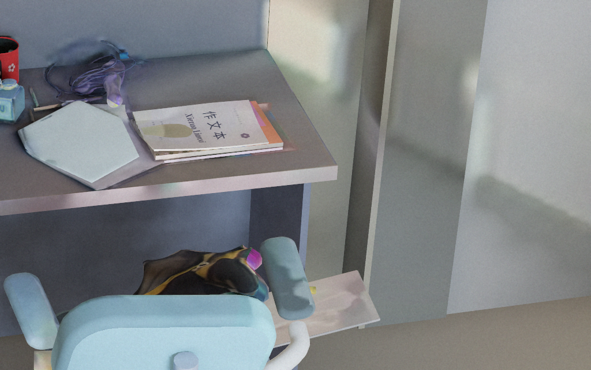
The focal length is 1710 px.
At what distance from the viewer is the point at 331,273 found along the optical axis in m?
4.54

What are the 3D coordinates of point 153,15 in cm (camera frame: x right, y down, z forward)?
(-33.2, -39.4, 400.2)

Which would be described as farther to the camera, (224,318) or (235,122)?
(235,122)

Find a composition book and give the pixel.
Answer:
(235,127)

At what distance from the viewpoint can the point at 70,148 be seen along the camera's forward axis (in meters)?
3.66

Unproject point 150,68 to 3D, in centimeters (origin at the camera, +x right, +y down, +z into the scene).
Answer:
(-34.0, -27.2, 401.6)

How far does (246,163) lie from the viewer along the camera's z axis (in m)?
3.67

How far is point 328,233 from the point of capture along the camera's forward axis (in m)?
4.47

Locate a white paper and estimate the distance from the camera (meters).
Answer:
(64, 134), 3.707 meters

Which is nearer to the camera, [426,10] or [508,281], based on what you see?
[426,10]

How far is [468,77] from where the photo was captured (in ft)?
13.62

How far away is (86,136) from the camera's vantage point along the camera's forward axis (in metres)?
3.70

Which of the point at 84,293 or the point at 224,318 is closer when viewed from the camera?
the point at 224,318

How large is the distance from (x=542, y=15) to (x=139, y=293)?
127.3 cm

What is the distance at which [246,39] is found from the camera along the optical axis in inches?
161.66

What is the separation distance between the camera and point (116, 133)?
3.72m

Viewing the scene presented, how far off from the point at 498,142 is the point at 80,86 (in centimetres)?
108.3

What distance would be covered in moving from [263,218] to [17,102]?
30.29 inches

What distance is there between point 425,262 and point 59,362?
1.44 meters
